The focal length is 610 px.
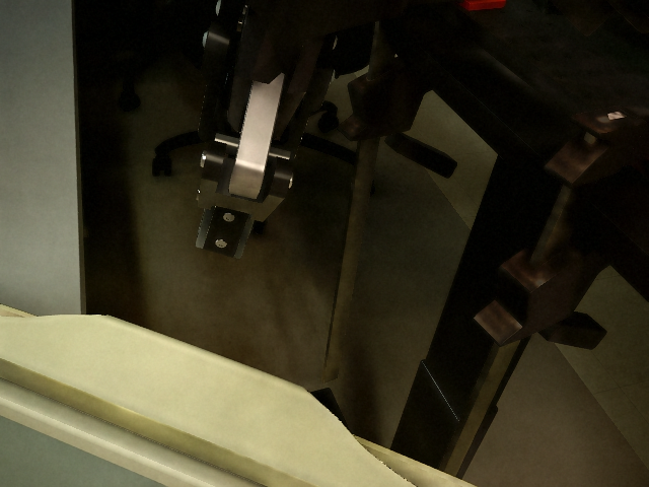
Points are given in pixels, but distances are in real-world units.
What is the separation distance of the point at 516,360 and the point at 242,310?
0.91m

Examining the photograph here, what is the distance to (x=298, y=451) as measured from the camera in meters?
0.23

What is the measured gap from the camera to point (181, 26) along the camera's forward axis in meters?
1.42

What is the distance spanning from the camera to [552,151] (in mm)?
327

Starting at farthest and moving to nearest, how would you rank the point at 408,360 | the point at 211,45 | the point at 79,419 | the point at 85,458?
the point at 408,360, the point at 85,458, the point at 79,419, the point at 211,45

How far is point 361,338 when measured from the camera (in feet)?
4.48

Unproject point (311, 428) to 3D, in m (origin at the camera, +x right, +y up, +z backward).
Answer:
(-0.005, -0.073, -0.240)

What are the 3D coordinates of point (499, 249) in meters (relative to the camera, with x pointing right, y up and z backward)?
(0.141, -0.004, -0.491)

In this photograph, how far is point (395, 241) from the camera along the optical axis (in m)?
1.63

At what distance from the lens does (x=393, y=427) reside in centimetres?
120.2

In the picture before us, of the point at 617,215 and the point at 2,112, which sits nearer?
the point at 617,215

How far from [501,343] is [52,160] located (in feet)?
1.48

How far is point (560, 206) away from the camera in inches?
11.27

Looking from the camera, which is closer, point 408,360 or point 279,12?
point 279,12

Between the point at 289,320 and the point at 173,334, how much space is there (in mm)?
256

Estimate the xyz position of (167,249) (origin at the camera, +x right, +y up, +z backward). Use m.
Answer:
(-0.390, -0.014, -1.515)

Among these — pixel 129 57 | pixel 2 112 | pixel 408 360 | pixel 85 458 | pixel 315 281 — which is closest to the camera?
pixel 85 458

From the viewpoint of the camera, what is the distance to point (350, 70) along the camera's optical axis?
1.46 metres

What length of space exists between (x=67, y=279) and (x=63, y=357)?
22.7 cm

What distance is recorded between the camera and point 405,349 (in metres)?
1.35

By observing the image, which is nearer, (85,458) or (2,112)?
(85,458)

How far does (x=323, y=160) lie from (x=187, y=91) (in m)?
0.59

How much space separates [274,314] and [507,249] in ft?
3.15
